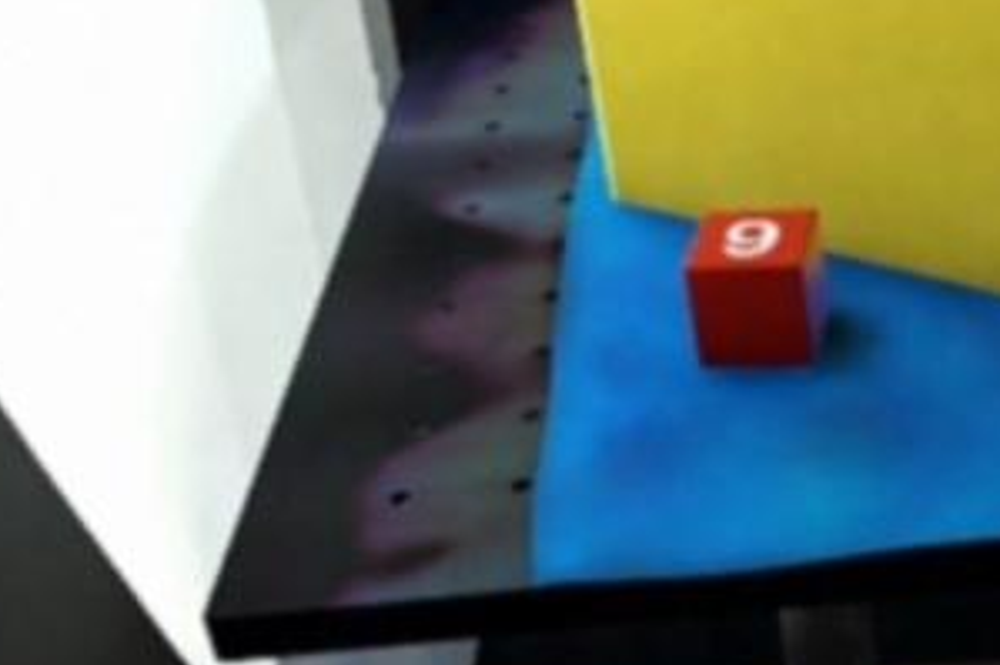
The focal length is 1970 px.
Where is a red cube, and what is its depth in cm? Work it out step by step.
Position in the image: (737, 282)
Opposite edges: (753, 210), (758, 367)
Size in the image = √((758 − 753)² + (367 − 210)²) = 157 px
Actual size ≈ 4.1 cm
Depth = focal length × actual size ÷ size in the image = 1970 × 4.1 ÷ 157 = 51.4 cm
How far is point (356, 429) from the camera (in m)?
0.506
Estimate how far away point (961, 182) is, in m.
0.502
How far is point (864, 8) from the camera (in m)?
0.497
